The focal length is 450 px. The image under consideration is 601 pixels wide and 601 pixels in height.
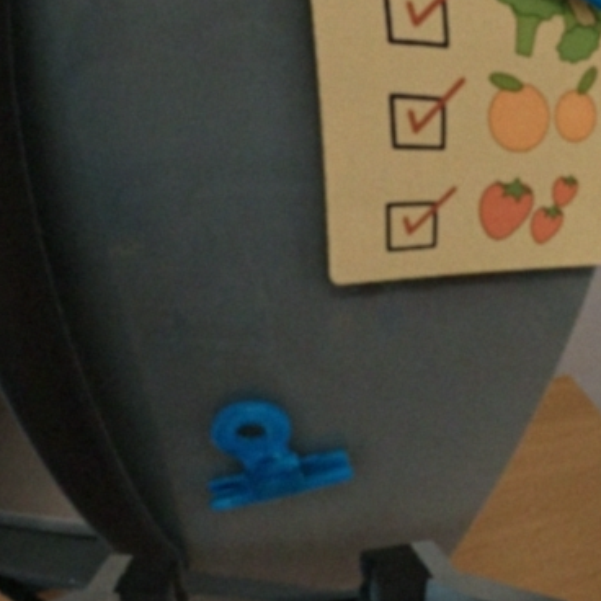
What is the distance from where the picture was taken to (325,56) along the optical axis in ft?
0.248

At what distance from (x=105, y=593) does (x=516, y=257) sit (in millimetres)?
116

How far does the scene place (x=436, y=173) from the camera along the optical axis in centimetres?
9.2

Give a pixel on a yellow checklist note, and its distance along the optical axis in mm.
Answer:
[459,129], 87 mm

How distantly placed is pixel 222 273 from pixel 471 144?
0.063 metres

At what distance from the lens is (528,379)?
0.466 feet

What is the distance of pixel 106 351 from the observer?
4.53 inches

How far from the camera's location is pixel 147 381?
0.122m

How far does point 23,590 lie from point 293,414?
268 mm

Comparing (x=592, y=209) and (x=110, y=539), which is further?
(x=110, y=539)

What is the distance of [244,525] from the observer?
17.0 centimetres

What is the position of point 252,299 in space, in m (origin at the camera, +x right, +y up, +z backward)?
(-0.012, 0.000, -0.110)

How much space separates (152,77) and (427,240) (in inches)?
2.68

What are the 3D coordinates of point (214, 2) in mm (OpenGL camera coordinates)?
(-15, 56, -72)

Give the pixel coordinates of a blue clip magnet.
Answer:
(280, 466)

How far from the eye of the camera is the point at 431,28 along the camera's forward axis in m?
0.074

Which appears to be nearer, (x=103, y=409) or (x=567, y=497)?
(x=103, y=409)

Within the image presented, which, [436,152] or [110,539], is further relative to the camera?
[110,539]

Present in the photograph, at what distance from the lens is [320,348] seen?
0.121 metres
